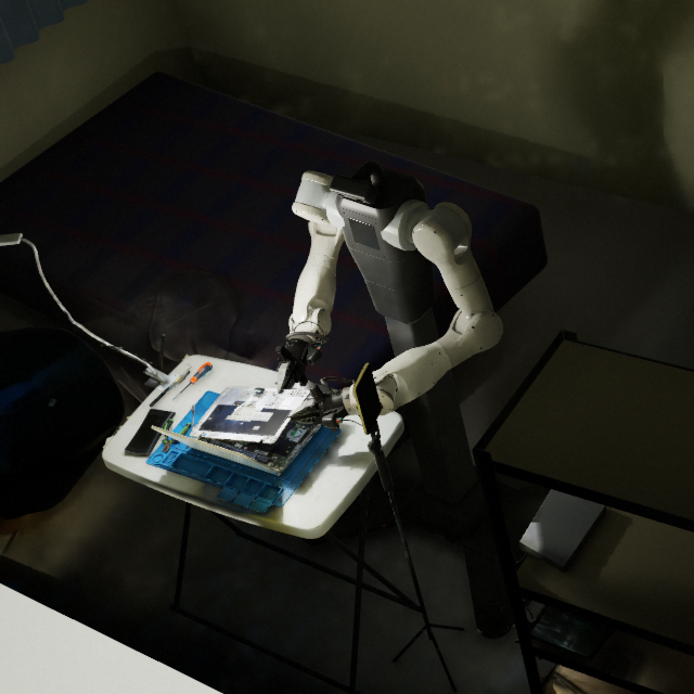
Which one is more distant from the lens: the laptop cover panel @ 239,413 or the spot at pixel 178,323?
[a] the spot at pixel 178,323
[b] the laptop cover panel @ 239,413

a

How far away from the viewer does the blue silicone work mat @ 219,473 sit?
[a] 14.6 m
[b] 4.5 m
[c] 8.1 m

b

Which is farther away in this picture, the spot at pixel 322,320 or the spot at pixel 60,278?
[a] the spot at pixel 60,278
[b] the spot at pixel 322,320

a

Camera-to-spot at pixel 478,560 range?
[a] 4.9 m
[b] 2.8 m
[c] 1.6 m
[d] 0.9 m

a

When you look at this photo, can you tell me which of the two, the spot at pixel 298,148 or the spot at pixel 415,329, is positioned farther away from the camera that took it?
[a] the spot at pixel 415,329
[b] the spot at pixel 298,148

b

